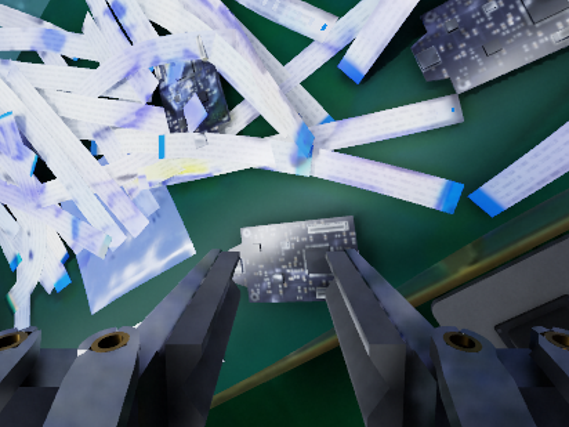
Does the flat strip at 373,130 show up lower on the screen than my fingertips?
No.
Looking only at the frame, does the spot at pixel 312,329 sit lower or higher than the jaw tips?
Lower.
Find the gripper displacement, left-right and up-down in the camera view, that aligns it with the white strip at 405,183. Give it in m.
0.060 m right / 0.034 m up.
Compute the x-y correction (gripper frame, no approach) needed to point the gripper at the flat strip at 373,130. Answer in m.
0.046 m right / 0.060 m up.
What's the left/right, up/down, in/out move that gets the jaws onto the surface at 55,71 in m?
0.159 m left / 0.107 m up / 0.104 m forward.
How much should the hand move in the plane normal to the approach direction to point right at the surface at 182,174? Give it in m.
0.060 m left / 0.036 m up.
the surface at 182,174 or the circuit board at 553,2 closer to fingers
The surface at 182,174.
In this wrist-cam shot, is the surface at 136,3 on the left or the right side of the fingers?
Left.
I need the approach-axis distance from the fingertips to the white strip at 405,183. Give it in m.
0.029 m.
